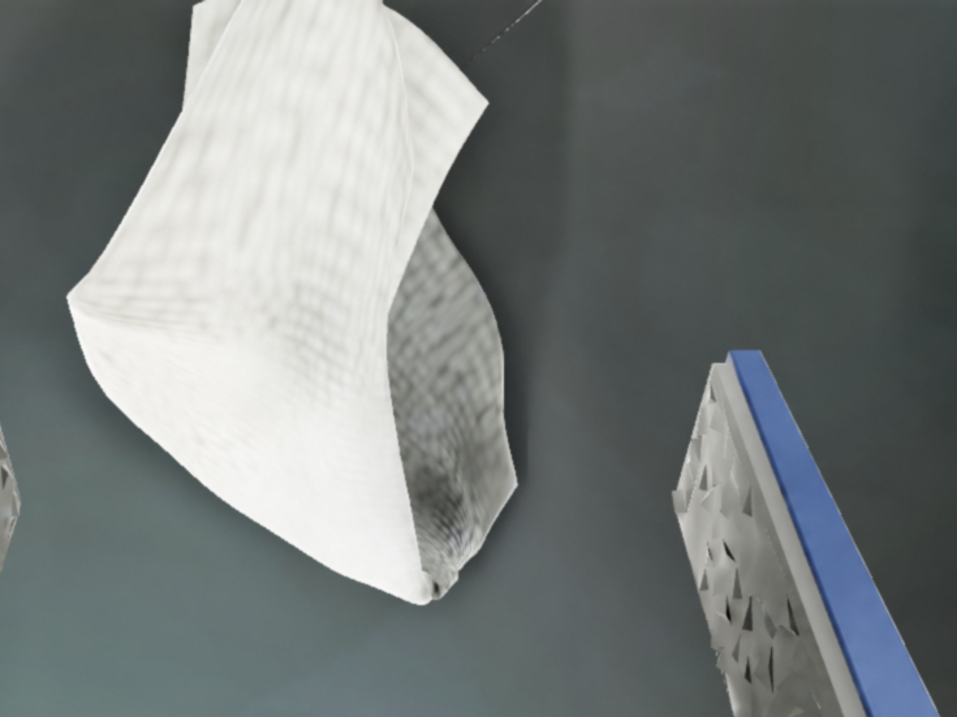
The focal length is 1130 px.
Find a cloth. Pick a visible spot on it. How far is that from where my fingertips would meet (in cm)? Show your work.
Where the fingertips would meet: at (347, 434), depth ≈ 14.3 cm
Cloth: at (287, 370), depth ≈ 20.7 cm
Forward = object depth − fingertip depth = 20.7 − 14.3 = 6.4 cm
Right of the fingertips ≈ -1.1 cm
Down from the fingertips ≈ -0.8 cm
Distance = √(forward² + right² + down²) = √(6.4² + (-1.1)² + (-0.8)²) = 6.5 cm
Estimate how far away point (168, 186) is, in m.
0.202
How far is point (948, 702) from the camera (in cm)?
27.7
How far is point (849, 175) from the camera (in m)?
0.265
